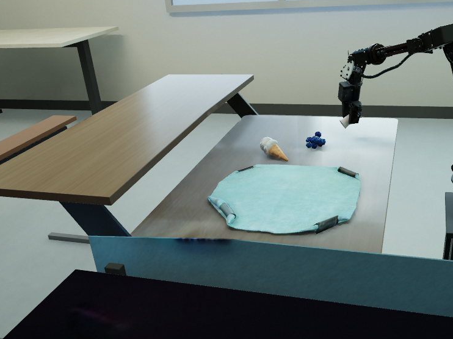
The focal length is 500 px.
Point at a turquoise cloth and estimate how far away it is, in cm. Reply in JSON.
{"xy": [335, 200], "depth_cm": 101.1}
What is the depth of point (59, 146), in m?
1.04
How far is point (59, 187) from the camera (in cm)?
85.0
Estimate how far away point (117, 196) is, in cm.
82.7
